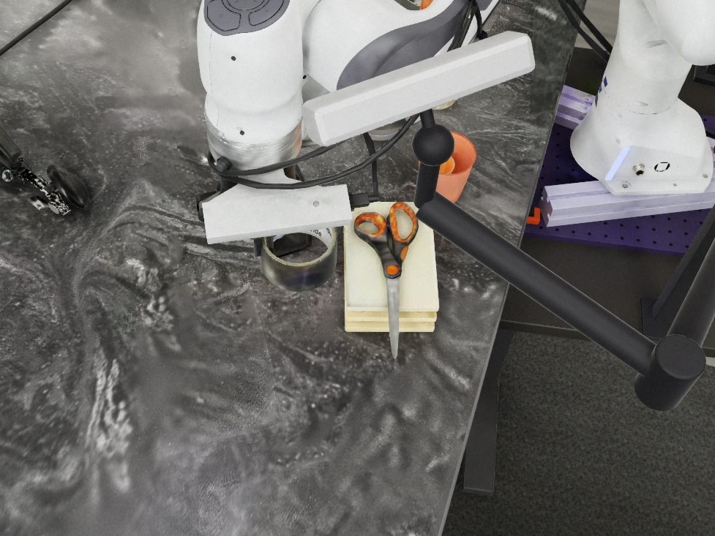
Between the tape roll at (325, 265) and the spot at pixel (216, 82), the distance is 0.3 m.
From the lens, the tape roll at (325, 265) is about 1.0 m away.
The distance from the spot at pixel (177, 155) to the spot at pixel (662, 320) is 0.7 m.
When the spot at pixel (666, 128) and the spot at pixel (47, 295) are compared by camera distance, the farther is the spot at pixel (666, 128).
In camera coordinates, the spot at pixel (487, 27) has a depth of 1.4 m.
